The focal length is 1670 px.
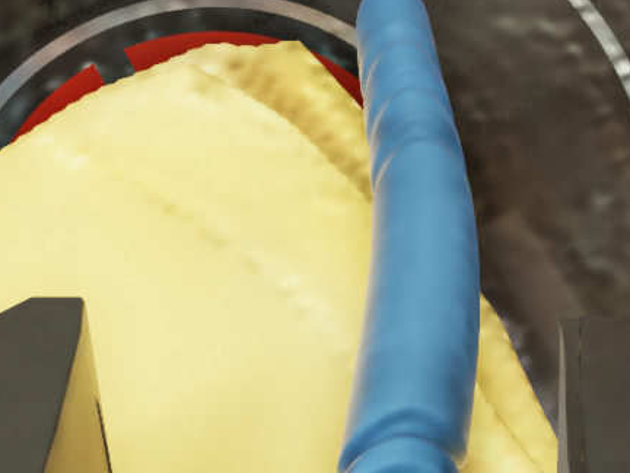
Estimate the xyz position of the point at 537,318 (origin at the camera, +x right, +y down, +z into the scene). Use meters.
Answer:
(0.025, 0.009, 0.184)

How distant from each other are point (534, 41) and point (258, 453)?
6.1cm

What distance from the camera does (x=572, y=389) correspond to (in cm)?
13.0

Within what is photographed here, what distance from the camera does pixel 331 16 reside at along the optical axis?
0.202m

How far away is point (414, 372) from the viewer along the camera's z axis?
0.501ft

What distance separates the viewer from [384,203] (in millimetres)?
165

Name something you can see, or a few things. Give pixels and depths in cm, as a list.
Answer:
- blue handled spoon [394,418]: 15.2 cm

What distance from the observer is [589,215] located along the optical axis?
0.189 meters

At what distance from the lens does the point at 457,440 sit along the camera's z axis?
0.156m

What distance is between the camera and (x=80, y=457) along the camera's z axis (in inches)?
5.47

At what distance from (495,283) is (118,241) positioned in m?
0.042

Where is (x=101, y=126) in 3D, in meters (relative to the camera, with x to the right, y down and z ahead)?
(-0.024, -0.012, 0.191)

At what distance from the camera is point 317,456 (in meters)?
0.173
